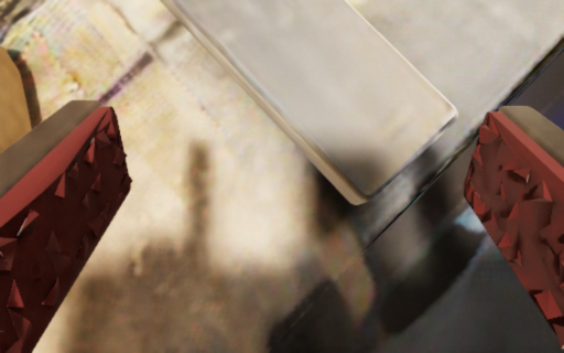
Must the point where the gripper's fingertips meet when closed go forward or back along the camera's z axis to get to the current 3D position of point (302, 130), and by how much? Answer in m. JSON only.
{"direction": "forward", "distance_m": 0.039}

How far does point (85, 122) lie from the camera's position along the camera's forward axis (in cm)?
6.1

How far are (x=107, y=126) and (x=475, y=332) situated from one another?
0.12 meters

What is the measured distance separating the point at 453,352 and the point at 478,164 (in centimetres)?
7.9

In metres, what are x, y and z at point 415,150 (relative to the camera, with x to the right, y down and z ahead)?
(0.036, -0.007, 0.109)

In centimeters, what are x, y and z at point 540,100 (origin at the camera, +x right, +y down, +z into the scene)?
(8.3, -2.4, 13.1)

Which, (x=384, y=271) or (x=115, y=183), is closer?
(x=115, y=183)

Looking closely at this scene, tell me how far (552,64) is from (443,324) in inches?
3.58

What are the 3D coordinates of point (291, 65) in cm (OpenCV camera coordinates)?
(0.3, -3.1, 11.3)

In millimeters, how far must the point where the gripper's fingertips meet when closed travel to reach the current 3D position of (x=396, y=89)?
52

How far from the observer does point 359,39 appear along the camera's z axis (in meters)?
0.11

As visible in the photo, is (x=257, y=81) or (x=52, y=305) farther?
(x=257, y=81)

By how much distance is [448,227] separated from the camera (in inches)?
4.97

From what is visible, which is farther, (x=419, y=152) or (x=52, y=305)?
(x=419, y=152)

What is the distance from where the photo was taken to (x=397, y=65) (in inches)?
4.40

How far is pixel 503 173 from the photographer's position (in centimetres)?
6.1

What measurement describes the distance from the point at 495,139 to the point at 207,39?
0.274 feet

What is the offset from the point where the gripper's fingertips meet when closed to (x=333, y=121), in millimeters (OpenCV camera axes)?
(11, -10, 38)

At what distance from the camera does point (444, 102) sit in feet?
0.36

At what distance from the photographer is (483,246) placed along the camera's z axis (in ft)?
0.41

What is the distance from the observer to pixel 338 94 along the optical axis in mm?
111

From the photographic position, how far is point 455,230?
0.414ft

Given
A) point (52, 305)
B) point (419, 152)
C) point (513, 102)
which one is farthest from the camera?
point (513, 102)

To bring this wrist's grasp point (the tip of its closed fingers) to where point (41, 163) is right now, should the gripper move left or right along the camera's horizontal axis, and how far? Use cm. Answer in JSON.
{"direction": "left", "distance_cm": 3.3}

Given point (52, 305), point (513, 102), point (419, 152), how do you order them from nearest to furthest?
1. point (52, 305)
2. point (419, 152)
3. point (513, 102)

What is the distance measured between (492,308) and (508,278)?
0.01 m

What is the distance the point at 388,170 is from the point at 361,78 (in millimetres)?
26
